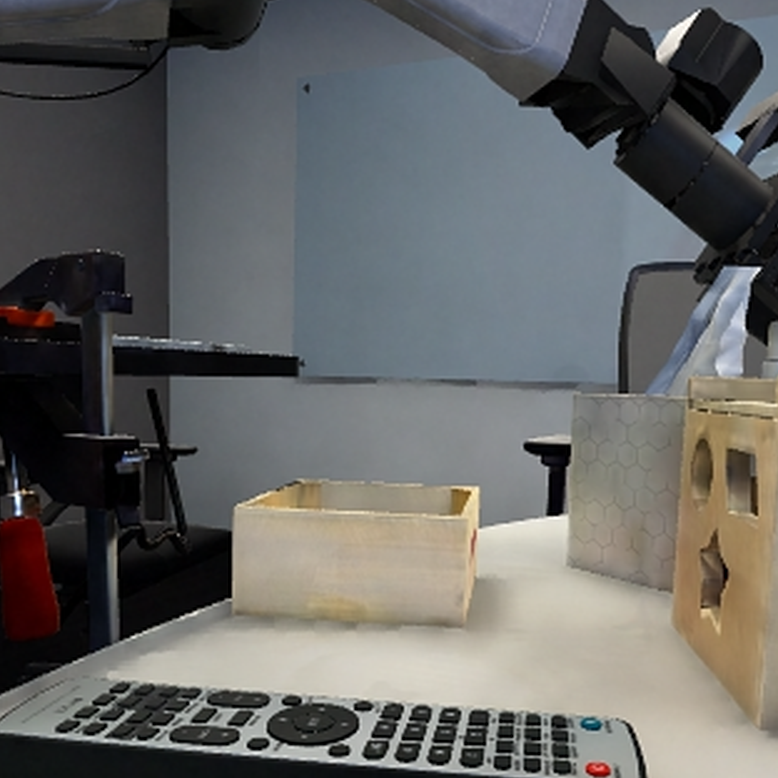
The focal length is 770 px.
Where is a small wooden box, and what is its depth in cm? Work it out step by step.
Location: (292, 564)
Opposite edges: (232, 547), (476, 557)
Apparent size = sqrt((476 - 232)^2 + (557 - 547)^2) = 244 px
Real size: about 14.0 cm
Depth = focal length * real size / apparent size = 770 * 14.0 / 244 = 44.2 cm
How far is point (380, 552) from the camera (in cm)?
42.2
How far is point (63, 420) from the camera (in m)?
0.39
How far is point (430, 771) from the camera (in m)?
0.22
